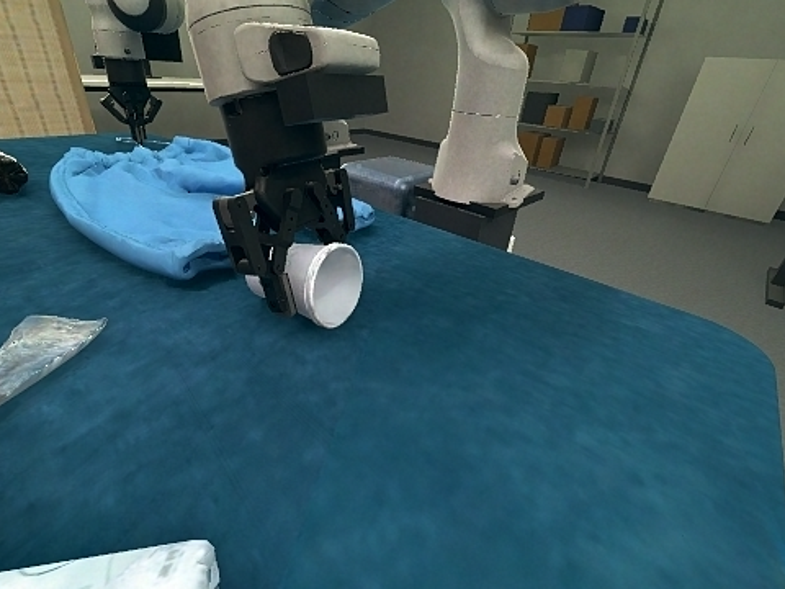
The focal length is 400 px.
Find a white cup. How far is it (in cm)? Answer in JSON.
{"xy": [331, 278], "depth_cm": 38.8}
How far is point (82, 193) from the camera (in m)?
0.557
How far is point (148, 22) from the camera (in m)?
0.744
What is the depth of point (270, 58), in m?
0.251
